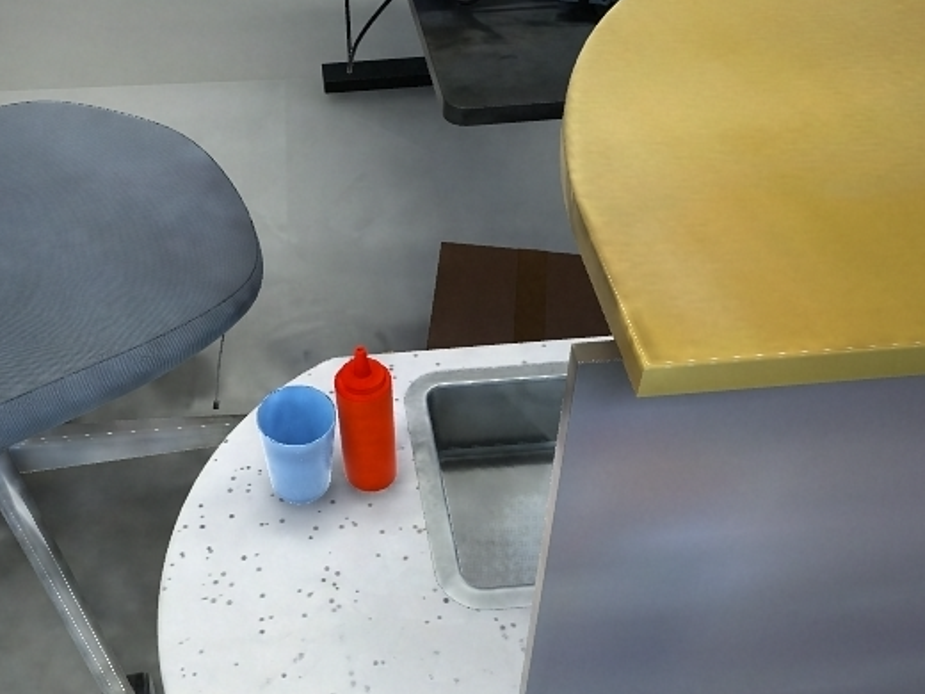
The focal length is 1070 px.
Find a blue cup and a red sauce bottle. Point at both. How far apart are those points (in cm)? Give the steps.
Blue cup: pixel (285, 436), depth ≈ 69.1 cm
Red sauce bottle: pixel (370, 452), depth ≈ 65.9 cm
Difference across the image ≈ 5.4 cm
Depth difference = 69.1 - 65.9 = 3.2 cm
Straight-line distance = √(difference across the image² + depth difference²) = √(5.4² + 3.2²) = 6.3 cm
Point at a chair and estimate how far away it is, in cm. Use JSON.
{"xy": [139, 246], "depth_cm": 102.8}
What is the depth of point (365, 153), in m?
1.892
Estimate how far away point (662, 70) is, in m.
0.269
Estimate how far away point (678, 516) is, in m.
0.247
